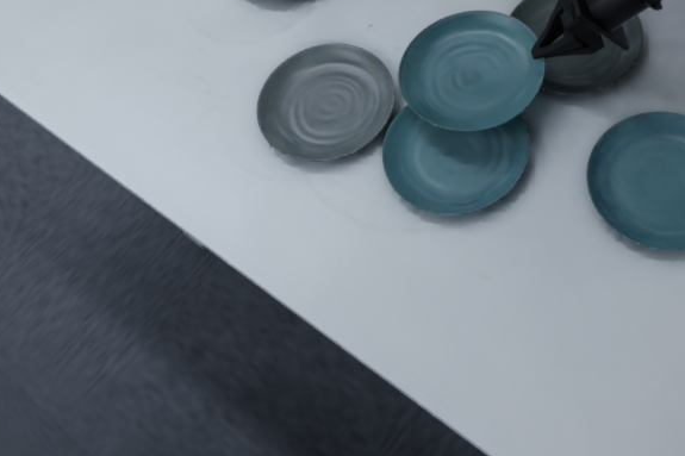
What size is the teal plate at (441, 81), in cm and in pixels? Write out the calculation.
Actual size ≈ 18.4 cm
Edge pixels: (398, 71), (544, 71)
Size in the image = 544 - 398 = 146 px
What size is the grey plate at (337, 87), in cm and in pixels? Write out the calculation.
Actual size ≈ 18.4 cm
Edge pixels: (258, 124), (393, 80)
Size in the image = sqrt((393 - 258)^2 + (124 - 80)^2) = 142 px
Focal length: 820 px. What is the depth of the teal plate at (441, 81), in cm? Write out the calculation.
Distance = focal length * actual size / size in the image = 820 * 18.4 / 146 = 103.3 cm
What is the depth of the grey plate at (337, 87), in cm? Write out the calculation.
Distance = focal length * actual size / size in the image = 820 * 18.4 / 142 = 106.3 cm
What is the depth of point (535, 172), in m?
1.015
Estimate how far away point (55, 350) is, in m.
1.775
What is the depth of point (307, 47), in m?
1.149
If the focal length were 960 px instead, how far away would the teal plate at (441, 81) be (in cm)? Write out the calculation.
Distance = focal length * actual size / size in the image = 960 * 18.4 / 146 = 121.0 cm
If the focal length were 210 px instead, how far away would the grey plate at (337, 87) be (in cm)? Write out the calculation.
Distance = focal length * actual size / size in the image = 210 * 18.4 / 142 = 27.2 cm
